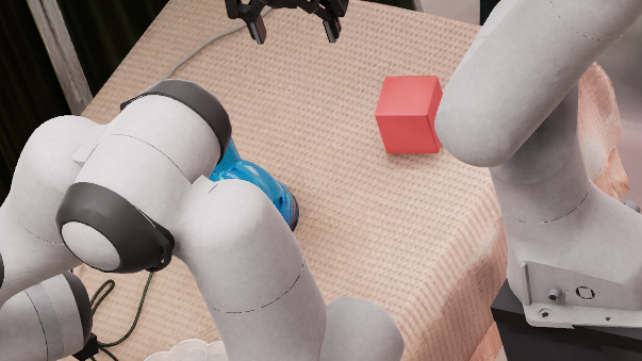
[request] How far off is the red cube block at pixel (x=414, y=129) from the spot at pixel (x=509, y=272)? Use a full sentence.
[reply] The distance separating the spot at pixel (x=509, y=272) and the red cube block at pixel (x=414, y=129) is roughly 0.29 m.
[request] Compute the depth of the spot at pixel (x=299, y=315) in camera coordinates. Use a full sentence.
[reply] Seen from the camera, the spot at pixel (x=299, y=315) lies at a depth of 3.06 m.
[request] Could you estimate how far the red cube block at pixel (x=414, y=129) is from the camera? Use a full sentence.
[reply] The distance from the camera to the red cube block at pixel (x=414, y=129) is 3.90 m.
